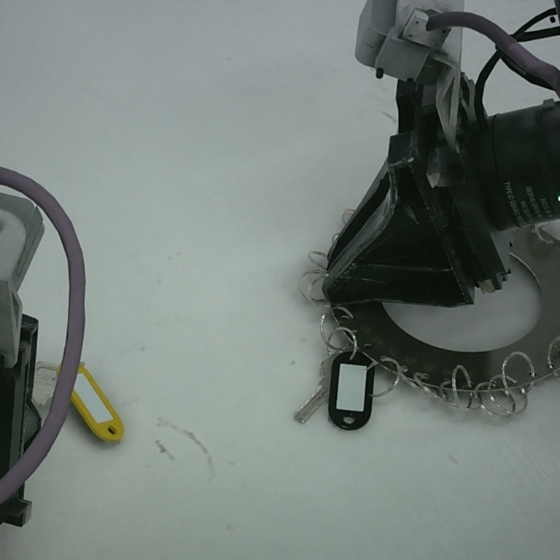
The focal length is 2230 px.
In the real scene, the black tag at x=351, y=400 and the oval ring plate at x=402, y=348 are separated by four centimetres, point to point.
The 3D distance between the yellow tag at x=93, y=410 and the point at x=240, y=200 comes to eighteen centimetres.
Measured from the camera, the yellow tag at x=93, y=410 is one hundred ten centimetres away.
